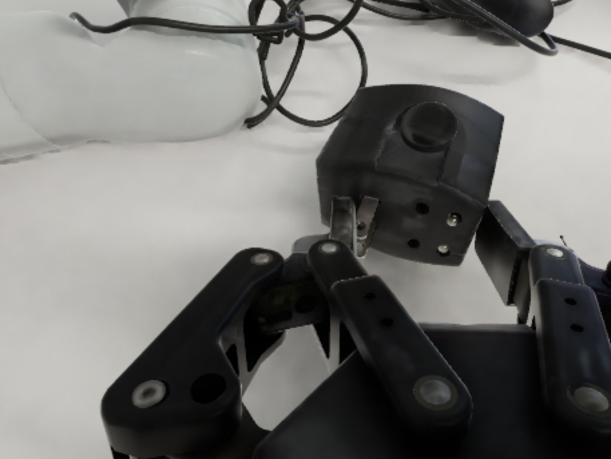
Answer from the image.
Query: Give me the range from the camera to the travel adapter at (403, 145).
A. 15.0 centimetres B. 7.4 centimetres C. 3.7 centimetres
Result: A.
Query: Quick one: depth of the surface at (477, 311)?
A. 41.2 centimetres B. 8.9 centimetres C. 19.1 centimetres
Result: C.
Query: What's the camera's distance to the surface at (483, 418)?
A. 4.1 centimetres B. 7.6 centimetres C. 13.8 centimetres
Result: B.
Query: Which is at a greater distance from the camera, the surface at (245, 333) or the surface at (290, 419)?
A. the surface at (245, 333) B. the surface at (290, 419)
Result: A.
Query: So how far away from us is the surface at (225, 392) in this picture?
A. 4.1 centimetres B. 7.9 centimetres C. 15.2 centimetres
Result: B.
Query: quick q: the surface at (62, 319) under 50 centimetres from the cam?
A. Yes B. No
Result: A.
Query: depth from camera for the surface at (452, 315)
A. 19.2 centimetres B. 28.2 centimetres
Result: A.
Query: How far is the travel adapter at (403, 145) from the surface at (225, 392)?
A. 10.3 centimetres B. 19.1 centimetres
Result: A.
